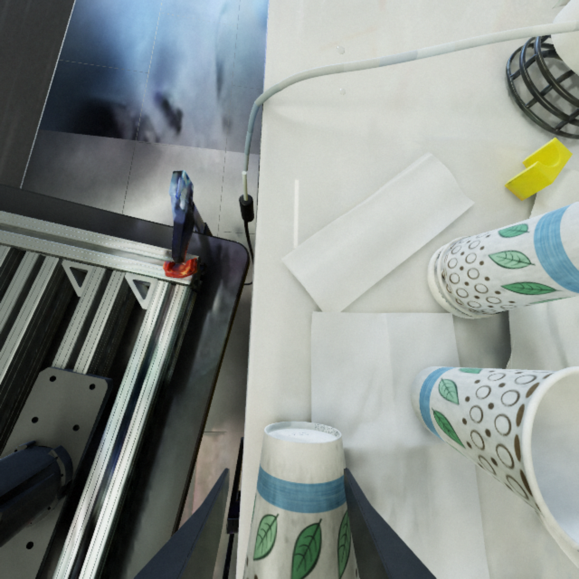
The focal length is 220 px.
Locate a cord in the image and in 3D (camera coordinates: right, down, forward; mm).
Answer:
(548, 28), at (243, -245, 210)

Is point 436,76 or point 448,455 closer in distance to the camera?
point 448,455

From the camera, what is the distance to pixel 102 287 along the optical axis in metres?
0.269

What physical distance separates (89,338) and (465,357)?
0.410 m

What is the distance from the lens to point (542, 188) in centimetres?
26.3

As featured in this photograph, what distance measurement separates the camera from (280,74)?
279mm

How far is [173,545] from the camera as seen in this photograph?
0.317 feet

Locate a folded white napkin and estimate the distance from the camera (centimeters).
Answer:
[388, 211], 24.9 centimeters

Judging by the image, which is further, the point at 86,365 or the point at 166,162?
the point at 166,162

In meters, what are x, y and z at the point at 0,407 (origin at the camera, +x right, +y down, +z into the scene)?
(-0.307, 0.125, 0.237)

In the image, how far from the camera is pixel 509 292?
0.607 ft

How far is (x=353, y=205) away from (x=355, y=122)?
11.5cm

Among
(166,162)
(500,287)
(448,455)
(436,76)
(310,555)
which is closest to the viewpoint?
(310,555)

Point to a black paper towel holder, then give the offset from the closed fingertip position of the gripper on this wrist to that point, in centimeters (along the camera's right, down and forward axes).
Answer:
(554, 83), offset (33.6, -38.1, 13.8)

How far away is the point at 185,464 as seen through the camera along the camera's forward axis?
26.9 centimetres

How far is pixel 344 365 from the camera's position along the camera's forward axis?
219 millimetres

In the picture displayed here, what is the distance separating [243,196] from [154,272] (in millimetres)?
245

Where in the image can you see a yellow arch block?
[535,178]

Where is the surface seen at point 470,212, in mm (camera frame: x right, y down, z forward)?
(222, -95, 274)

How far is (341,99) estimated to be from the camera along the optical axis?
28.3cm

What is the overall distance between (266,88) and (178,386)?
38.6 centimetres
